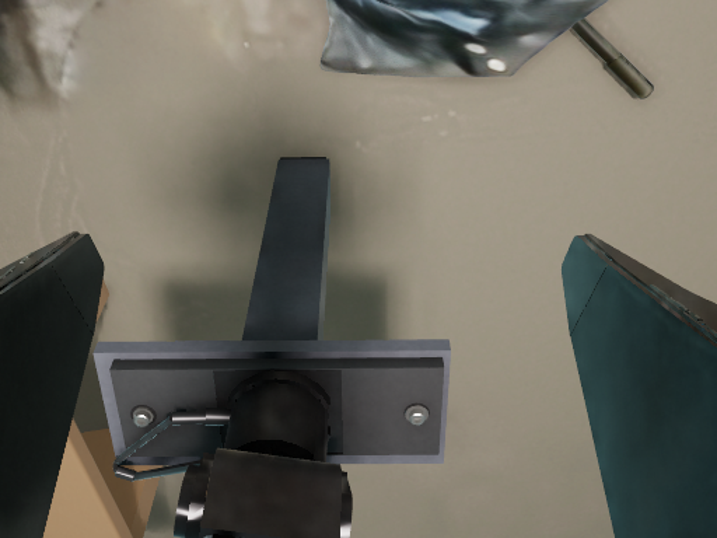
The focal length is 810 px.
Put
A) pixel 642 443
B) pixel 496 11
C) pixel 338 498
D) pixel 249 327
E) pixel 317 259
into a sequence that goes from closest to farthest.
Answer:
pixel 642 443, pixel 338 498, pixel 249 327, pixel 317 259, pixel 496 11

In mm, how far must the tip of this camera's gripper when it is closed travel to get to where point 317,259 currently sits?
510

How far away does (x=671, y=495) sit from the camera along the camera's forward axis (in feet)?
0.352

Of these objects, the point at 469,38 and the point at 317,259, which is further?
the point at 469,38

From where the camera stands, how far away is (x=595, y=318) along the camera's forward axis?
0.441 ft

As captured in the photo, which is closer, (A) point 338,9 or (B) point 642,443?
(B) point 642,443

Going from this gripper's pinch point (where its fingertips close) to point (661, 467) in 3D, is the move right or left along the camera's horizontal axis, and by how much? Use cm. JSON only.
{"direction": "right", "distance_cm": 4.6}

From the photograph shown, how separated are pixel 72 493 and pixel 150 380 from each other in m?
0.317

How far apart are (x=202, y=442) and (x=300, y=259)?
178 millimetres

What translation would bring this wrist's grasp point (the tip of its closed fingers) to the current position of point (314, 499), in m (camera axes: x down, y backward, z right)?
(0.121, -0.257, -0.017)

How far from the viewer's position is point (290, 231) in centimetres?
69.4

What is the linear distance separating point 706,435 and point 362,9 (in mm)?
655

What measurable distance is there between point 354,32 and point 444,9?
3.98 inches

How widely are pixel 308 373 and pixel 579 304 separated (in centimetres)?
37.6

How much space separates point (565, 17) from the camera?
2.408ft

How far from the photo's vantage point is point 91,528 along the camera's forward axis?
0.784 metres

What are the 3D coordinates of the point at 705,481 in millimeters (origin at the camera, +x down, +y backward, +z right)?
(25, -98, 42)

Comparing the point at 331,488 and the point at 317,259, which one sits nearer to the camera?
the point at 331,488

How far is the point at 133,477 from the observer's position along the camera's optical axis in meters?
0.539

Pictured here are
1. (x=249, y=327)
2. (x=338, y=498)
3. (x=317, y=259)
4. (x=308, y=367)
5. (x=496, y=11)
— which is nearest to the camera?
(x=338, y=498)

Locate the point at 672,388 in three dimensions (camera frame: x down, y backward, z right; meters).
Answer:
(0.016, -0.106, 0.041)

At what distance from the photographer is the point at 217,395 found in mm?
517

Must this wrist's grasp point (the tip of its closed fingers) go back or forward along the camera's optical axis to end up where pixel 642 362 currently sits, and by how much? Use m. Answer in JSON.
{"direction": "back", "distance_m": 0.029}

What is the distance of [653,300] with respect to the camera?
11.1cm

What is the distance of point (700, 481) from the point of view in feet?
0.324

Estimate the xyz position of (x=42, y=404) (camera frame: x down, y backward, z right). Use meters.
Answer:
(0.021, -0.127, -0.049)

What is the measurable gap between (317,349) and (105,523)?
0.394 metres
